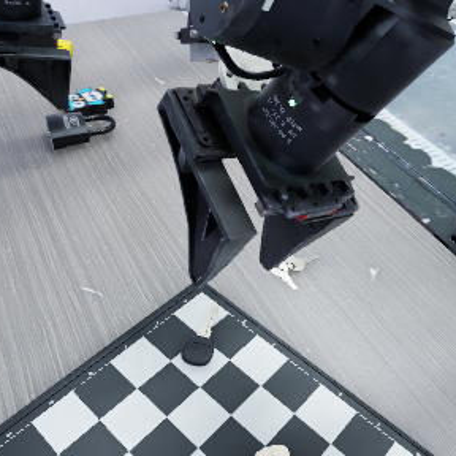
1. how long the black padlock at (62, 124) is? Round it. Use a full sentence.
Lengthwise, the black padlock at (62, 124) comes in at around 9 cm.
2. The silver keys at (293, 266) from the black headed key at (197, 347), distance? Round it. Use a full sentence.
The direct distance between the silver keys at (293, 266) and the black headed key at (197, 347) works out to 15 cm.
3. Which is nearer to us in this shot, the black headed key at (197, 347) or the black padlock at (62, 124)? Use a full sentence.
Of the black headed key at (197, 347) and the black padlock at (62, 124), the lower depth value goes to the black headed key.
